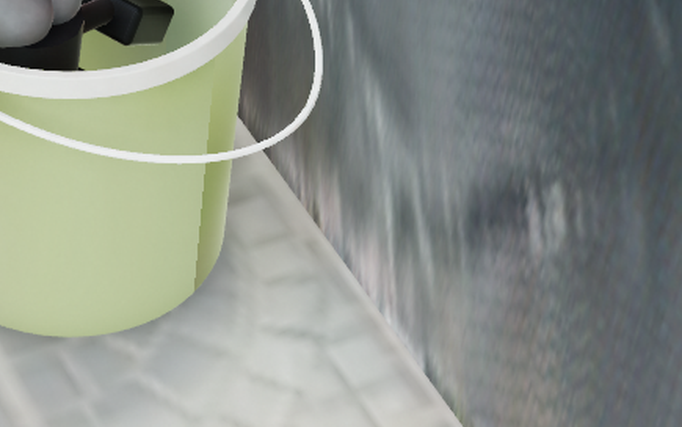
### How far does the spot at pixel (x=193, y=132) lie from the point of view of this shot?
Estimated at 118 cm.

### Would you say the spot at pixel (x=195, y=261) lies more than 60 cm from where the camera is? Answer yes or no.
Yes.

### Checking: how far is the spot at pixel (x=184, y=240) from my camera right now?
Depth: 124 cm.

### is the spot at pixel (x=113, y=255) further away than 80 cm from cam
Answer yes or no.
Yes.

